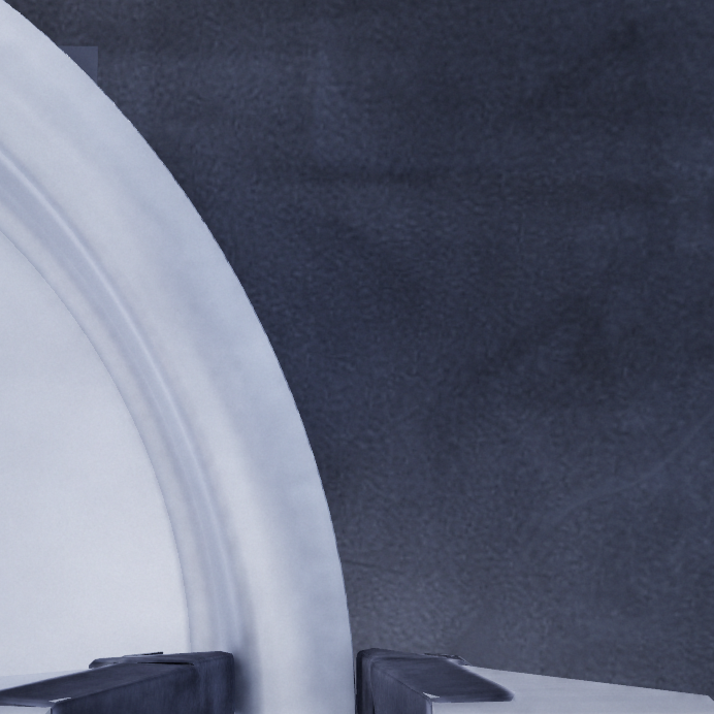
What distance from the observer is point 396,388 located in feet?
0.67

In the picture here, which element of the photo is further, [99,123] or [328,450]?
[328,450]

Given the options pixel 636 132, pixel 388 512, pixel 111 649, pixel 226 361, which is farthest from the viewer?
pixel 388 512

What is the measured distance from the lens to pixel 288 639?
0.14 m

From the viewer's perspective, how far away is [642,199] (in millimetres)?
190

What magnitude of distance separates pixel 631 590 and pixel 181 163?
13.6 centimetres

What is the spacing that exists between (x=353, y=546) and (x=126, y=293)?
97mm

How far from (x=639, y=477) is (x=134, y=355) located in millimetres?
108

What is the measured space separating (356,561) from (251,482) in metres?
0.08

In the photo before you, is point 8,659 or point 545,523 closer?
point 8,659

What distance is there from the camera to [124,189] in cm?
13.5

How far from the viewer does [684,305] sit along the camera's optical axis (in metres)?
0.19

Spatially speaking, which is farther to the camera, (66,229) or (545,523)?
(545,523)

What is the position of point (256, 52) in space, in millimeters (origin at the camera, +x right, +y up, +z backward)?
(-22, 65, -205)

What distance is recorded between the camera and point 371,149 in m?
0.20

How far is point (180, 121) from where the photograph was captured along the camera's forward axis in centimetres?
21.0

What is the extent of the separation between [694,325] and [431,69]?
7.5 cm

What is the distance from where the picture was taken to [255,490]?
0.14 meters

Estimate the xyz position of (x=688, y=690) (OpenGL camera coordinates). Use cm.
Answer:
(7.1, -7.2, -19.8)

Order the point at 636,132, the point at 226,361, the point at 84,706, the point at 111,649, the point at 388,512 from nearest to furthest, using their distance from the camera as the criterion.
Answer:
the point at 84,706, the point at 226,361, the point at 111,649, the point at 636,132, the point at 388,512

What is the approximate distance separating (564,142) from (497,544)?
0.281 feet

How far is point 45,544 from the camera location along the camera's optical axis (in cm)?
16.4

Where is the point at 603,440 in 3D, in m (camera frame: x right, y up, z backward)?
(0.052, -0.018, -0.197)
